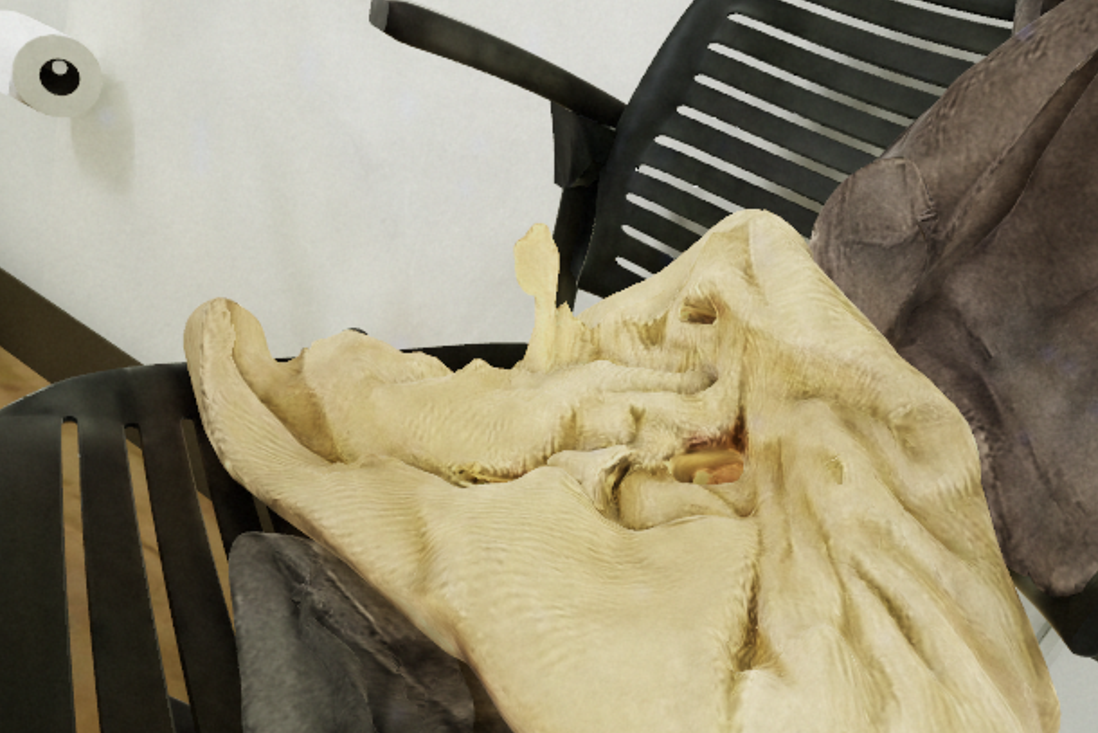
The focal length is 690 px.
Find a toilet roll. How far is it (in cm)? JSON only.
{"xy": [2, 58], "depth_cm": 85.5}
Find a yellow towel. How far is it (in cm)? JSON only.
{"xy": [558, 539], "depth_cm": 30.5}
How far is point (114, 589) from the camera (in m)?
0.265
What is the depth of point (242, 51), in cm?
85.8
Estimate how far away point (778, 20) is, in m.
0.512
